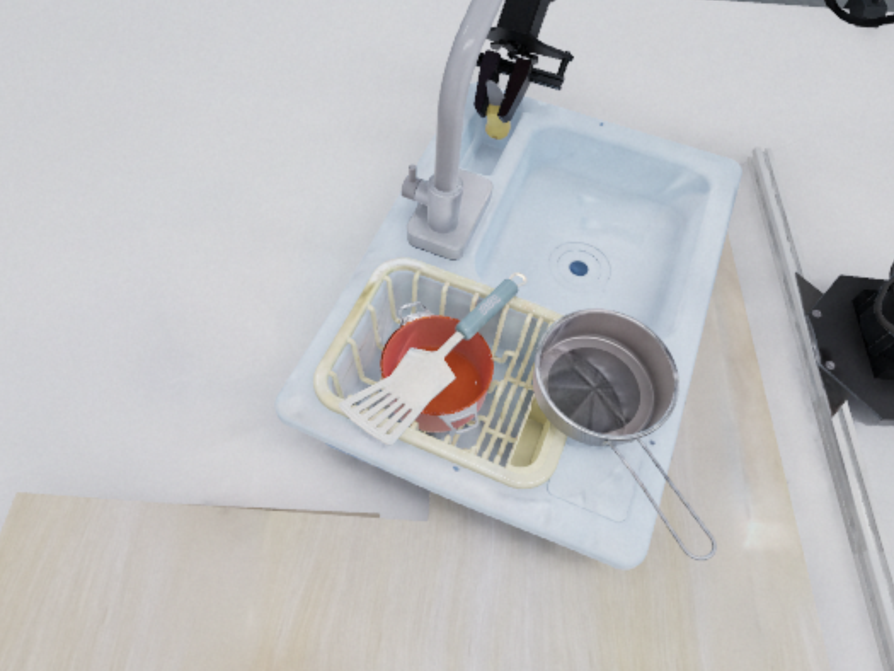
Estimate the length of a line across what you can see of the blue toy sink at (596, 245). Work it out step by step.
True size: about 27.4 cm
Opposite edges: (417, 162), (709, 298)
Apparent size = sqrt((709 - 417)^2 + (298 - 162)^2) = 322 px
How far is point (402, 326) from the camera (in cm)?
47.9
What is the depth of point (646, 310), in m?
0.55
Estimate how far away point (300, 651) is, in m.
0.44
